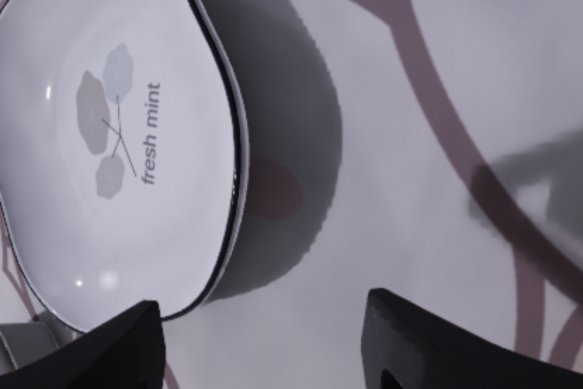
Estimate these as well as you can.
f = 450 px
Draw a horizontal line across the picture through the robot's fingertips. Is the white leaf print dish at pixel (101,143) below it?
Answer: no
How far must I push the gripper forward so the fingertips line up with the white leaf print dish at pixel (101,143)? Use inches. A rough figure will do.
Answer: 6
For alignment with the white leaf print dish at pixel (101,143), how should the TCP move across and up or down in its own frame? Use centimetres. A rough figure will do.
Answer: left by 8, down by 1
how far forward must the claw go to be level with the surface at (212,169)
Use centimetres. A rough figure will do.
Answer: 11
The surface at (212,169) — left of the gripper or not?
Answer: yes
